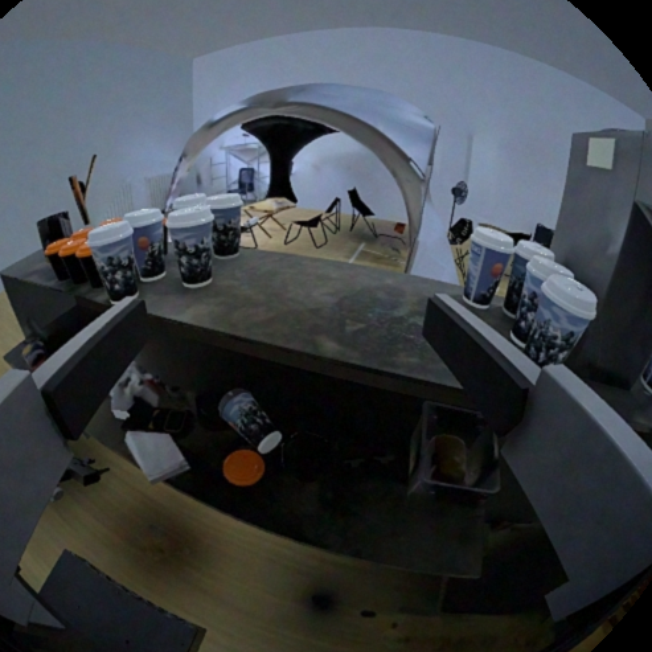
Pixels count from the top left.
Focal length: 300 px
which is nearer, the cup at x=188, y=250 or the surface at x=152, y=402 cup at x=188, y=250
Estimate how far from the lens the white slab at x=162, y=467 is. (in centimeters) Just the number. 51.1
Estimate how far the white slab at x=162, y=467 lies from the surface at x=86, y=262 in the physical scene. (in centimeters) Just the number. 46.8
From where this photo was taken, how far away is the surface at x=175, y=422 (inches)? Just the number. 24.5
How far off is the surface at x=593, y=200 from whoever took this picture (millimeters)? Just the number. 338
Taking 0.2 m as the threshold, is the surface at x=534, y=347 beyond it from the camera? Yes.
